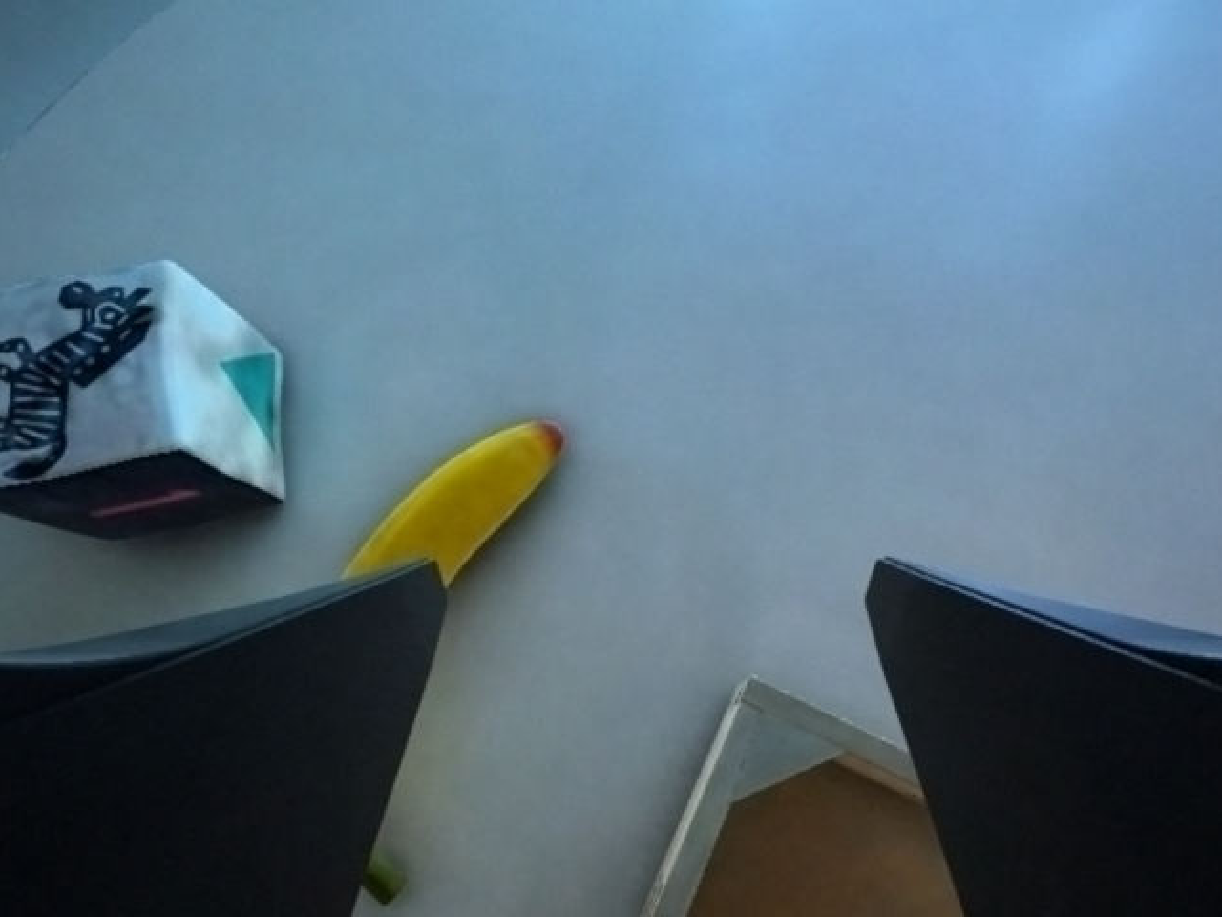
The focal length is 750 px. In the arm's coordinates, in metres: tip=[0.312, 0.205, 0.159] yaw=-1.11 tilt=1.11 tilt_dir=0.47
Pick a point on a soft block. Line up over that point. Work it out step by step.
Soft block: pixel (69, 444)
Going straight down, the gripper lands at: (659, 677)
Error right in the picture ≈ -0.196 m
Error up in the picture ≈ 0.067 m
Picture right, in the arm's axes = (cos(yaw), sin(yaw)) = (cos(-1.11), sin(-1.11)) = (0.445, -0.896)
Picture up, in the arm's axes = (-sin(yaw), cos(yaw)) = (0.896, 0.445)
Move = error right × picture right + error up × picture up = -0.196 × (0.445, -0.896) + 0.067 × (0.896, 0.445) = (-0.027, 0.205) m
New position = tip + move = (0.312, 0.205) + (-0.027, 0.205) = (0.285, 0.410) m
Length of the move = √((-0.027)² + 0.205²) = 0.207 m
Lined up before the move (within 0.02 m)? 0.207 ≥ 0.02, so no
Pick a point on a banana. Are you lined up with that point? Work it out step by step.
Banana: pixel (447, 533)
Going straight down, the gripper lands at: (659, 677)
Error right in the picture ≈ -0.081 m
Error up in the picture ≈ 0.049 m
Picture right, in the arm's axes = (cos(yaw), sin(yaw)) = (cos(-1.11), sin(-1.11)) = (0.445, -0.896)
Picture up, in the arm's axes = (-sin(yaw), cos(yaw)) = (0.896, 0.445)
Move = error right × picture right + error up × picture up = -0.081 × (0.445, -0.896) + 0.049 × (0.896, 0.445) = (0.008, 0.094) m
New position = tip + move = (0.312, 0.205) + (0.008, 0.094) = (0.320, 0.299) m
Length of the move = √(0.008² + 0.094²) = 0.094 m
Lined up (within 0.02 m)? 0.094 ≥ 0.02, so no
